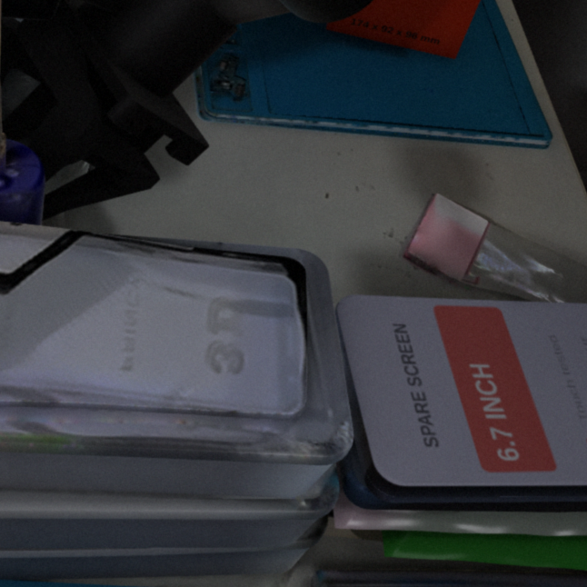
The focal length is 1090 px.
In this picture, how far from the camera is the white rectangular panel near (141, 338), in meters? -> About 0.398 m
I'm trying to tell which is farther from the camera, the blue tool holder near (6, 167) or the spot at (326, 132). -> The spot at (326, 132)
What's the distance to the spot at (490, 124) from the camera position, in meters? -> About 0.710 m
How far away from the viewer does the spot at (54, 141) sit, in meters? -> About 0.456 m
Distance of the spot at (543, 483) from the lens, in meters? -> About 0.425 m
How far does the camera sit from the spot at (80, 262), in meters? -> About 0.415 m
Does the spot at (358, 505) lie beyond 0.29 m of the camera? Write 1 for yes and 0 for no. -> 1
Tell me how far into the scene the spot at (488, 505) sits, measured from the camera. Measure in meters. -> About 0.439 m
